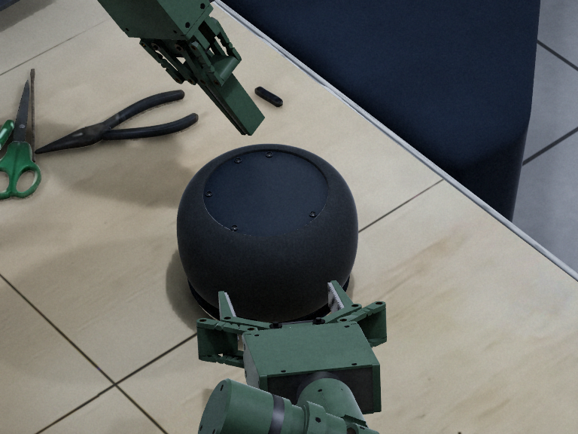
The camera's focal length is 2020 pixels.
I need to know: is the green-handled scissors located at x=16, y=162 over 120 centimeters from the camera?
Yes
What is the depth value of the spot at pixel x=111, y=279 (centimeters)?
Approx. 188 centimeters
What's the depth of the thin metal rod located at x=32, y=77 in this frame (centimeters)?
Approx. 208 centimeters
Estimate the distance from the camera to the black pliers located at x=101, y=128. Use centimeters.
Approx. 201 centimeters
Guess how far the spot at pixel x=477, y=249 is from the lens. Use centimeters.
Approx. 191 centimeters
